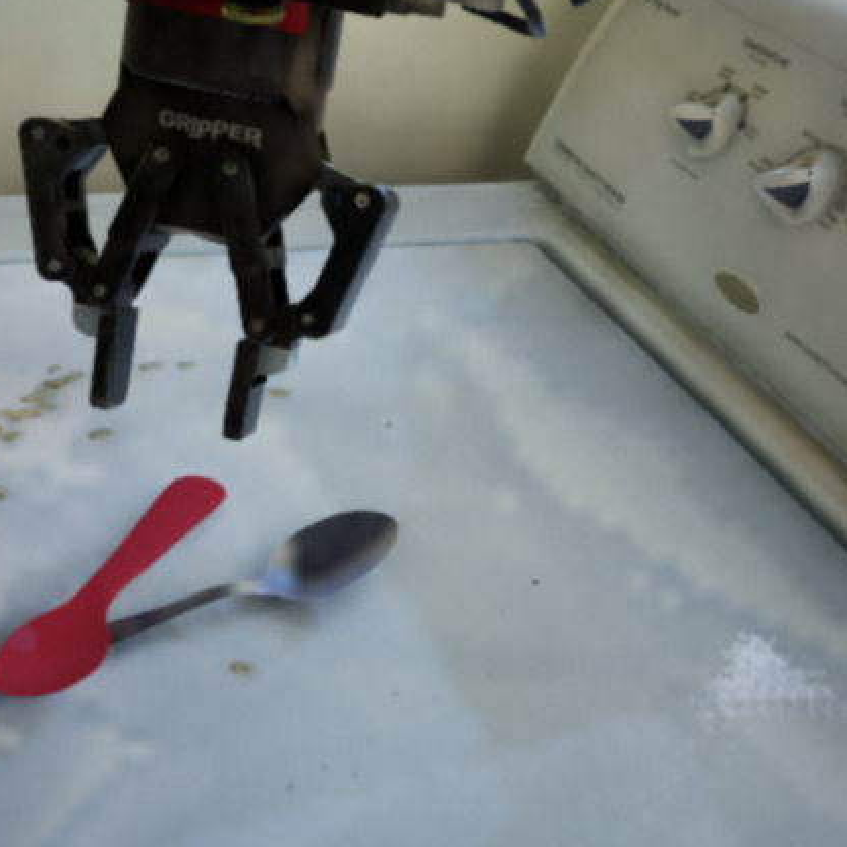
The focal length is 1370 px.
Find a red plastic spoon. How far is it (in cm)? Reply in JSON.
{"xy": [60, 642], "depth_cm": 47.4}
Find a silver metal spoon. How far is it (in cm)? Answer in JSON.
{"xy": [320, 569], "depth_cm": 52.9}
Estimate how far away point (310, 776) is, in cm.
44.9
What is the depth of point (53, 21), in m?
0.83
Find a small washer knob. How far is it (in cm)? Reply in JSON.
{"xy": [697, 135], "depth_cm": 77.6}
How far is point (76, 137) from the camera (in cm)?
49.6
